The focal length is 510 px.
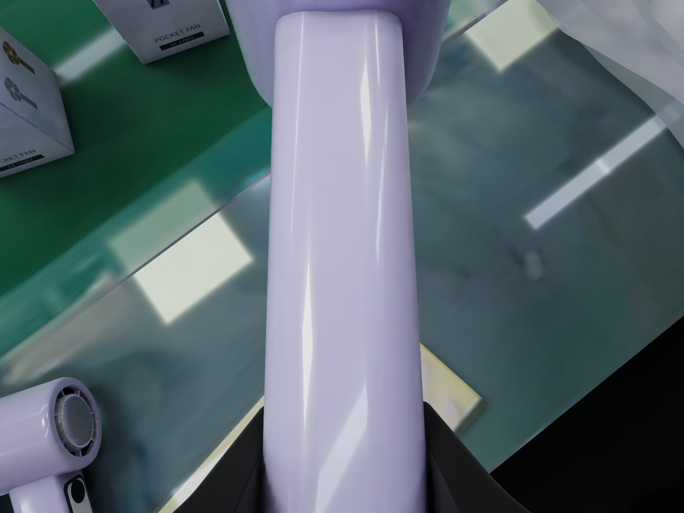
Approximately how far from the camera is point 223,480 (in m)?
0.075

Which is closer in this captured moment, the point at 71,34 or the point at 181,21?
the point at 181,21

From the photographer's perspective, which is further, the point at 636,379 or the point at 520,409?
the point at 636,379

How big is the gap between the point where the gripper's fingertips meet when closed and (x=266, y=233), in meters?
0.265

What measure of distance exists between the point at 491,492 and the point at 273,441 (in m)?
0.033

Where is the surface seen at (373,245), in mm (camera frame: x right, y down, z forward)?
(5, -2, 86)

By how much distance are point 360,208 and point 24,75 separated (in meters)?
0.358

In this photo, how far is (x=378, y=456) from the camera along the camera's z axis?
3.01 inches

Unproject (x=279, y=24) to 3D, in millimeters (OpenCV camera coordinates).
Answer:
(-13, -47, 104)

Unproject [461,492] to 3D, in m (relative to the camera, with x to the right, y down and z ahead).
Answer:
(0.016, 0.032, 0.071)

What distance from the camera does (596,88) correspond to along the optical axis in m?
0.367

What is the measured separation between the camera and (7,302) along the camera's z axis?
362mm

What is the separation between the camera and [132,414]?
34.4cm

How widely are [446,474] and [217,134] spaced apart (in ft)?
1.136

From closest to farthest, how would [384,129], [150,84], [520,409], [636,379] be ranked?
[384,129]
[520,409]
[150,84]
[636,379]

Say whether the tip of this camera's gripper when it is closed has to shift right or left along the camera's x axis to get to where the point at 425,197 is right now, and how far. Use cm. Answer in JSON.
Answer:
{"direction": "right", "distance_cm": 5.8}

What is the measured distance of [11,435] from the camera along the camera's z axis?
29.0 centimetres

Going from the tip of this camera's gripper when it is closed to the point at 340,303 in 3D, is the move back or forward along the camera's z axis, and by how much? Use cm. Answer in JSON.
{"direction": "back", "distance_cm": 2.4}

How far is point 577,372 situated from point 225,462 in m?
0.309

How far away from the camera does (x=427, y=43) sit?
0.122 m

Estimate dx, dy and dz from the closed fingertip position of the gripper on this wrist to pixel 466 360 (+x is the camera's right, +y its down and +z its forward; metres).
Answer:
(0.081, 0.033, 0.232)

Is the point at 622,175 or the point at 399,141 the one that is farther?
the point at 622,175

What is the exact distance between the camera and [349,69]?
96 mm

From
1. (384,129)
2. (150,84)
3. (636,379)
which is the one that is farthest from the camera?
(636,379)

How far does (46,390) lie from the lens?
0.994ft

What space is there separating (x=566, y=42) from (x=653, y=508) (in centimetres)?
70.0

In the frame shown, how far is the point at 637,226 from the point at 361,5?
320mm
